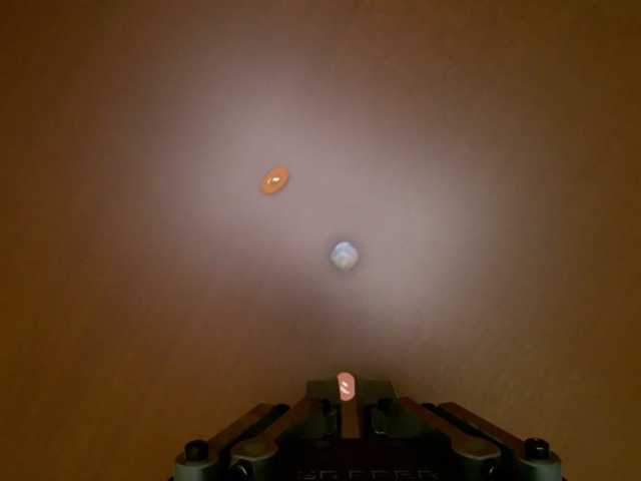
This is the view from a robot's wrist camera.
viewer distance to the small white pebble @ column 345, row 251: 277 millimeters
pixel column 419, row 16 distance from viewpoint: 290 millimeters
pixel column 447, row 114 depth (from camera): 287 millimeters
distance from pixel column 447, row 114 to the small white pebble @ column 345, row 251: 100 millimeters
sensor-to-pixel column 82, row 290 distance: 287 millimeters
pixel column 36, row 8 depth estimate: 295 millimeters
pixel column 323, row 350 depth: 282 millimeters
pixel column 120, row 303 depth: 286 millimeters
